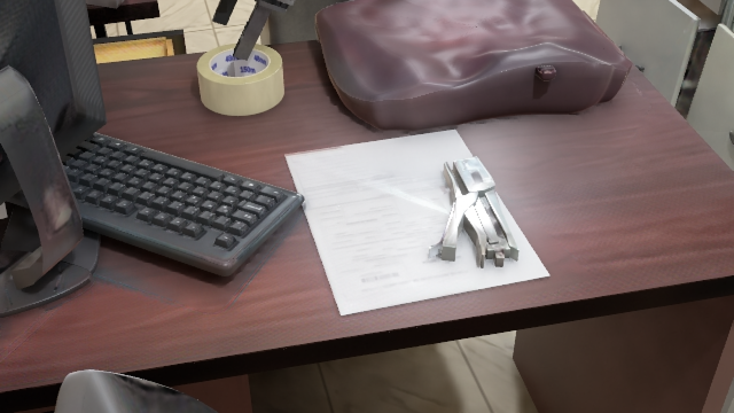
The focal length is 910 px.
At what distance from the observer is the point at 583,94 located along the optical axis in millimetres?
1127

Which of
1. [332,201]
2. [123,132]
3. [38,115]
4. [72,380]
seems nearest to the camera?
[72,380]

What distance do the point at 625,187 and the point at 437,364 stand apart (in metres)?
0.86

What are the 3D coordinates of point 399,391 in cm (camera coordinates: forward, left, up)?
(176.0, -6.3, -36.0)

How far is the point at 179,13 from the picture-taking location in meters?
3.06

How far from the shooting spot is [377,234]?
97.2cm

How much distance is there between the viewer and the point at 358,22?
1230 millimetres

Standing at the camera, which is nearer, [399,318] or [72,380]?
[72,380]

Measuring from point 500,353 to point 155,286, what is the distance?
1066 mm

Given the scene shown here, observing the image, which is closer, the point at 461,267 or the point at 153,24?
the point at 461,267

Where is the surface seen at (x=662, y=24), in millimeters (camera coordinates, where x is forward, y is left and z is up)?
(2352, -767, 472)

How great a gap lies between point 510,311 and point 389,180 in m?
0.24

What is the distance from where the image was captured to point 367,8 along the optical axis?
1.26 meters

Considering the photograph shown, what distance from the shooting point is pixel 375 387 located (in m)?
1.77

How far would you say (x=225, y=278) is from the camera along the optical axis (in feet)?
3.02

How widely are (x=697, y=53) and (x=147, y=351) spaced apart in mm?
1864

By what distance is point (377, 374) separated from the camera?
1.79 metres
